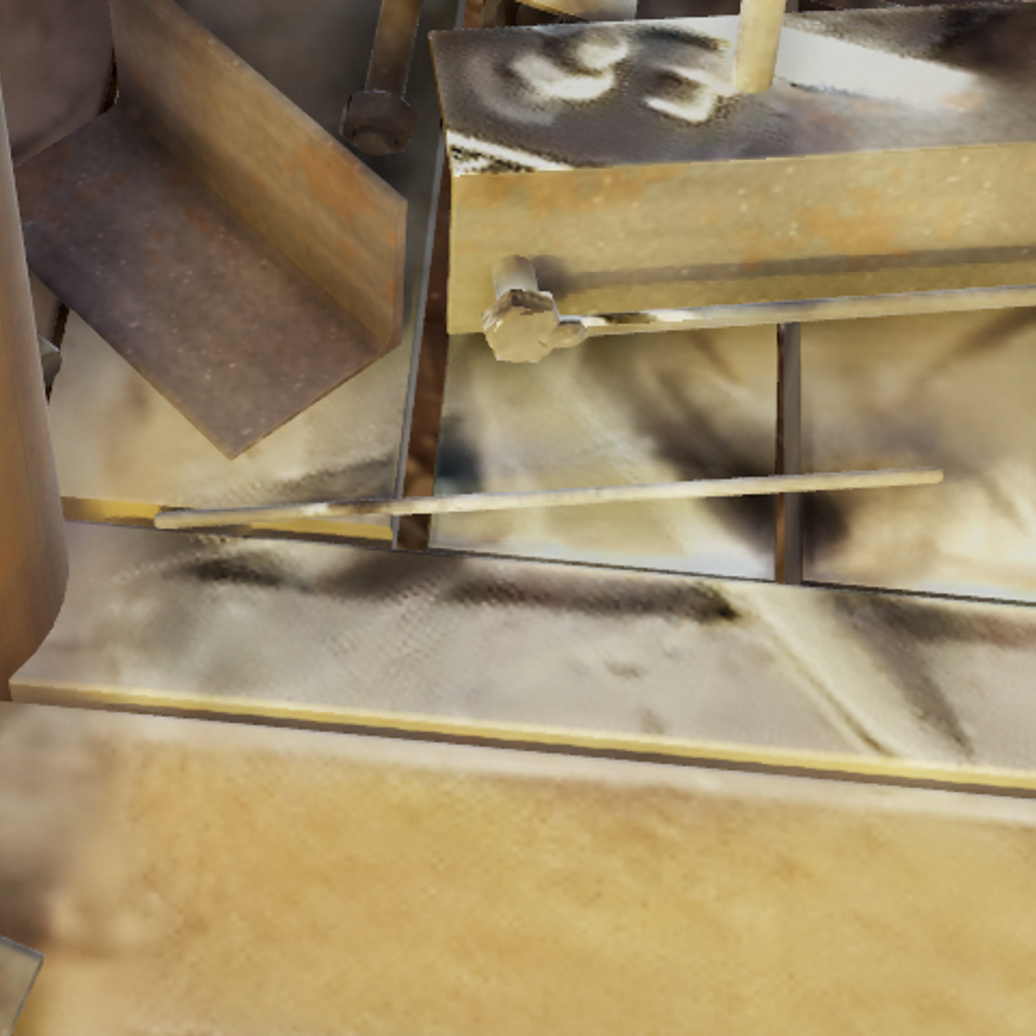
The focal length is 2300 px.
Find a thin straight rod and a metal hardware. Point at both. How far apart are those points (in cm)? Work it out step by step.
Thin straight rod: pixel (622, 491), depth: about 40.6 cm
Metal hardware: pixel (387, 132), depth: about 43.1 cm
Gap in the image plane: about 7.9 cm
Depth gap = 43.1 - 40.6 = 2.5 cm
Distance = sqrt(gap in the image plane^2 + depth gap^2) = sqrt(7.9^2 + 2.5^2) = 8.3 cm
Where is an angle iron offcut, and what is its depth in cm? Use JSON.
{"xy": [208, 214], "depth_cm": 43.7}
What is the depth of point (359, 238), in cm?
40.6
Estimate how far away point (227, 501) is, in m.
0.403
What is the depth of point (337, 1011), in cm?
35.7
